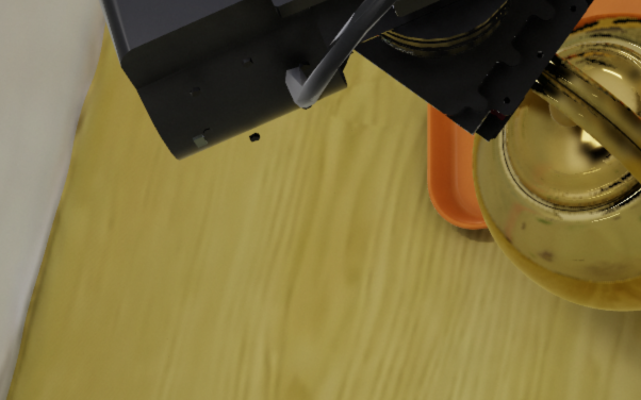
Input: Compared with the spot at pixel [406, 113], is the gold teapot near [626, 247] closer to the camera?
Output: Yes.
Input: Estimate depth: the spot at pixel [413, 169]. Use inches. Digits only.
Output: 39.8
Input: What is the distance between the camera and the spot at pixel [356, 288]? Use inches. Digits only.
Output: 39.7
Input: Let me know the depth of the spot at pixel [219, 204]. Use inches. Digits only.
Output: 42.1
Input: So how far is the spot at pixel [406, 113] from the gold teapot near [626, 247]? Use inches. Digits only.
Output: 9.4
Input: In this picture, how far from the camera is the spot at pixel [103, 93]? Use inches. Digits only.
Output: 44.7
Input: What's the range from the camera to the spot at pixel [518, 22]? Use inches. Digits only.
Output: 26.7
Input: What depth does the camera see the spot at pixel [111, 71] at? Use inches. Digits only.
Output: 44.8
